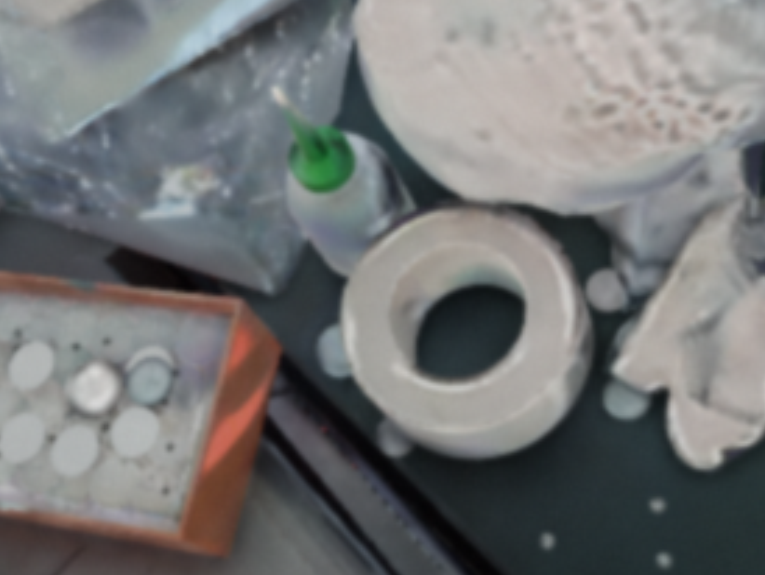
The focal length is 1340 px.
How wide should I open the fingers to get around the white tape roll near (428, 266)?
127 millimetres
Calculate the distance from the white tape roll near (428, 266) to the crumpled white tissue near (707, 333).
151 millimetres
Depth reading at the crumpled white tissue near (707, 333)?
690 millimetres
